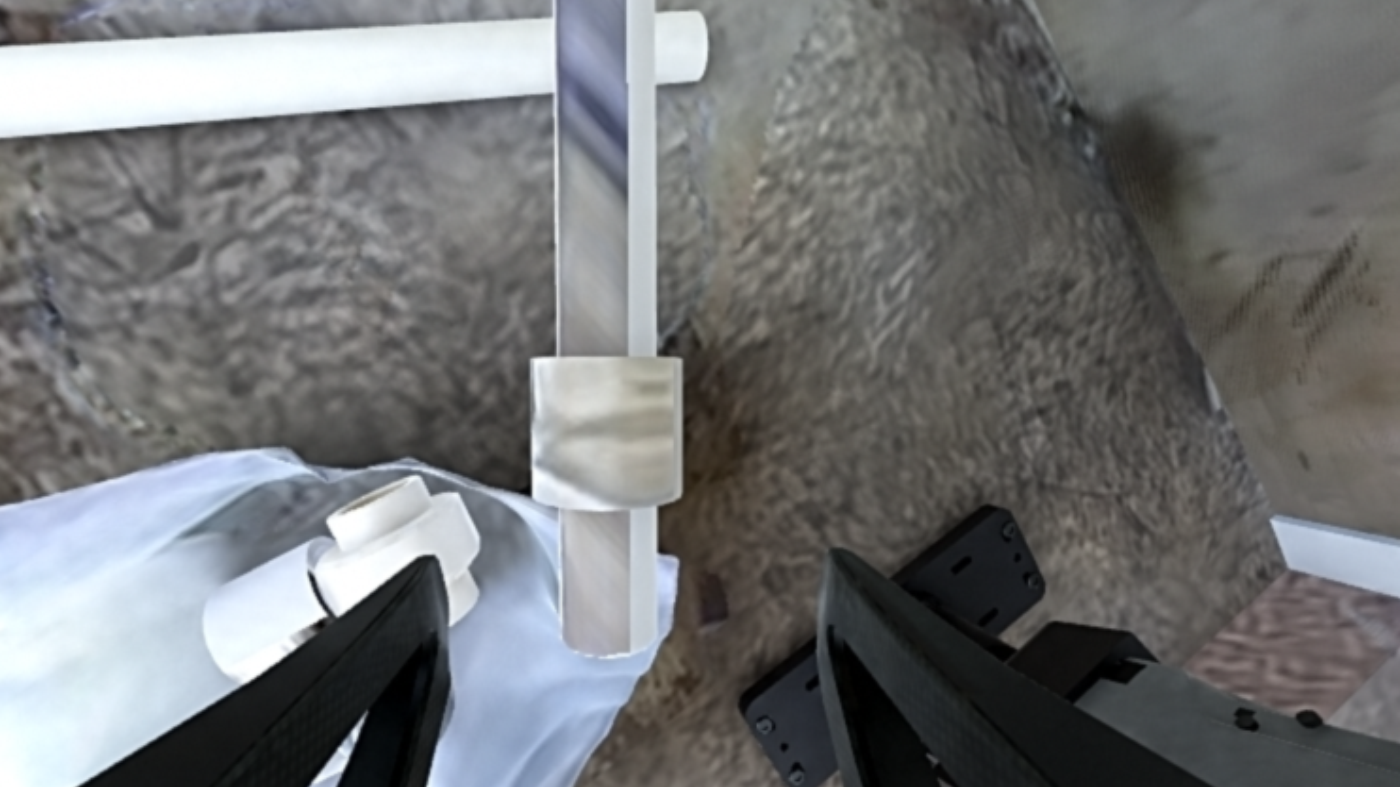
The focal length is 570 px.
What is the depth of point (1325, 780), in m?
0.126
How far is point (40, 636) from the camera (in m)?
0.188
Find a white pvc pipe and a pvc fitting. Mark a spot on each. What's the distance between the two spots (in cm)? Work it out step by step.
White pvc pipe: at (51, 102), depth ≈ 20.9 cm
Pvc fitting: at (587, 453), depth ≈ 13.3 cm
Difference in the image plane ≈ 23.7 cm
Depth difference = 20.9 - 13.3 = 7.6 cm
Distance = sqrt(difference in the image plane^2 + depth difference^2) = sqrt(23.7^2 + 7.6^2) = 24.9 cm
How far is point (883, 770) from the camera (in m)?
0.079
